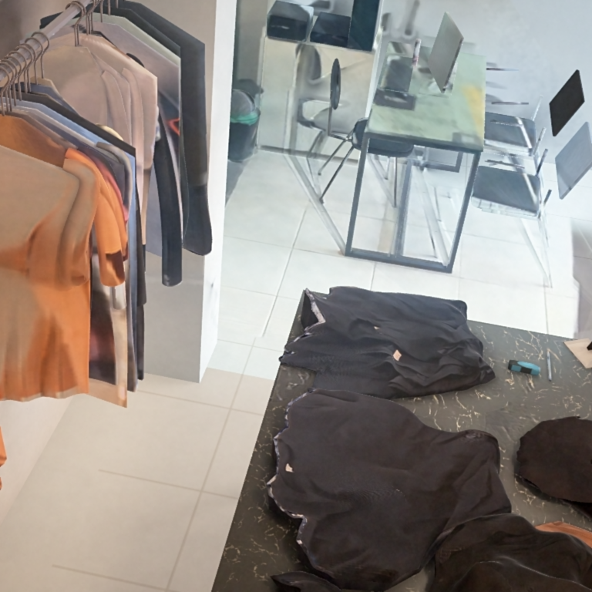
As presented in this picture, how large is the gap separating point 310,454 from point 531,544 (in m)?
0.568

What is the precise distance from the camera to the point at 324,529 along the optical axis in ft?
6.938

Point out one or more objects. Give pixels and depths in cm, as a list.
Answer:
- clothes rail (62, 21): 211.3 cm

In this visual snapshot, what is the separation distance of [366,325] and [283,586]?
35.62 inches

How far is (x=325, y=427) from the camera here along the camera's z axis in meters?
2.380

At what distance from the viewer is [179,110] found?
2503 millimetres

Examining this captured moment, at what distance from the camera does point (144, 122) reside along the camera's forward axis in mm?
2426

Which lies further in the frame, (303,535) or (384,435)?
(384,435)

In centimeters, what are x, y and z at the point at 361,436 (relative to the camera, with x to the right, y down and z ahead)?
(16.9, 36.0, 237.5)

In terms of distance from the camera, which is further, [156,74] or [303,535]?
[156,74]

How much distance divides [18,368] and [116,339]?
0.786ft

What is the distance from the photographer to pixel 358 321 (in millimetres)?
2703

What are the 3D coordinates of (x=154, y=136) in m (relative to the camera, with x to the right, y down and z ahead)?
(-0.374, -0.421, 2.453)

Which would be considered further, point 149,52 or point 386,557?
point 149,52

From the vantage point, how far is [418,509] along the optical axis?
219.0 cm

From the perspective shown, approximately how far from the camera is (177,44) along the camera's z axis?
256.1 centimetres

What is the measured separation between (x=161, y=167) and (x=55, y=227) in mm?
622

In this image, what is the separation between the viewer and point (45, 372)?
2199 mm
